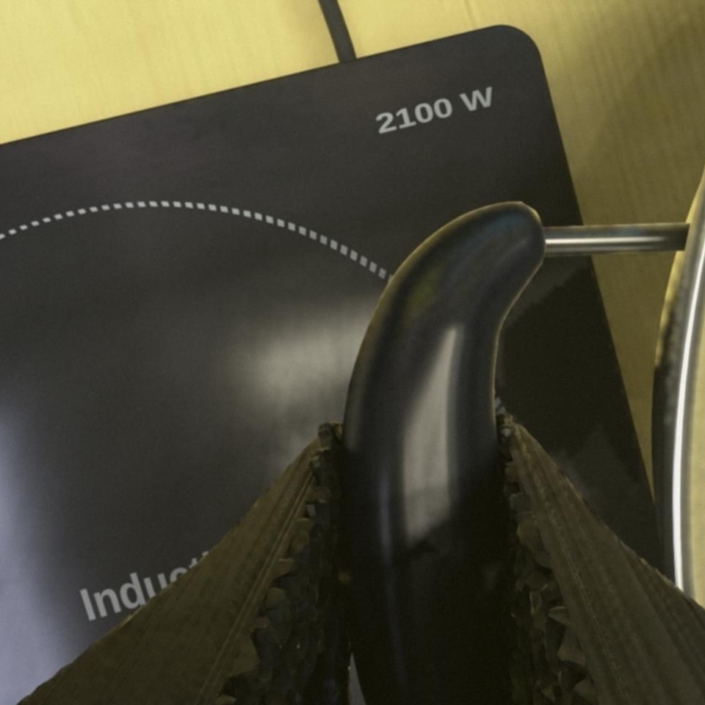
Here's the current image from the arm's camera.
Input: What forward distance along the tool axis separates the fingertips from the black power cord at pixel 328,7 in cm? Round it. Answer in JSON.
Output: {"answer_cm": 16}
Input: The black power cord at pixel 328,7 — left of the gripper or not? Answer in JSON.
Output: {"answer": true}
